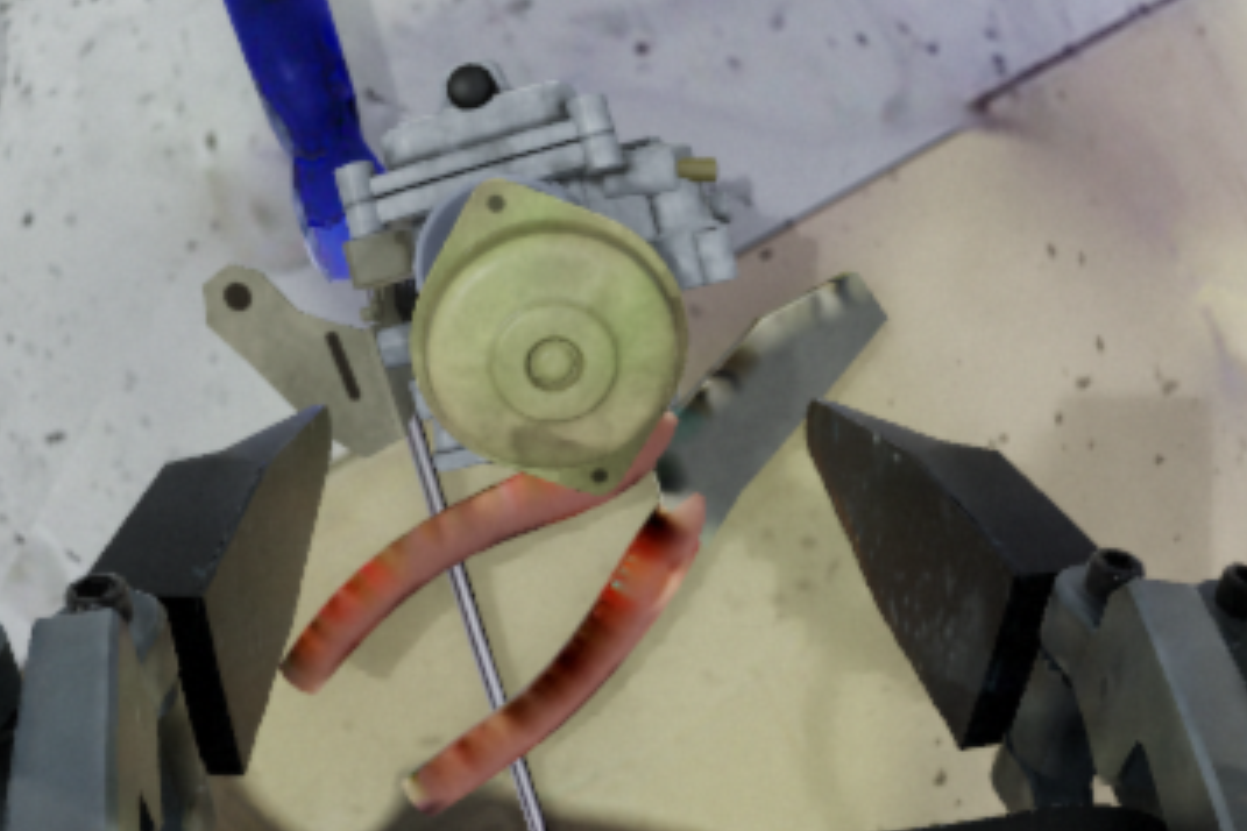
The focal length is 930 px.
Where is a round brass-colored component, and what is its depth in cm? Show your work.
Location: (588, 333)
Edge pixels: (426, 278), (670, 400)
Span in the image = √((670 − 426)² + (400 − 278)²) = 273 px
Actual span ≈ 5.0 cm
Depth = focal length × actual span ÷ span in the image = 930 × 5.0 ÷ 273 = 17.0 cm
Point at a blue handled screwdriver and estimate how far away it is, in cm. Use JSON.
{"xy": [284, 22], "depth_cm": 21.2}
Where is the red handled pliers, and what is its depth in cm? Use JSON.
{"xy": [742, 382], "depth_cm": 22.9}
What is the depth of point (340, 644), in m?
0.238
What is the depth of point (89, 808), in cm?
4.0
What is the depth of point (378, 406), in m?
0.194
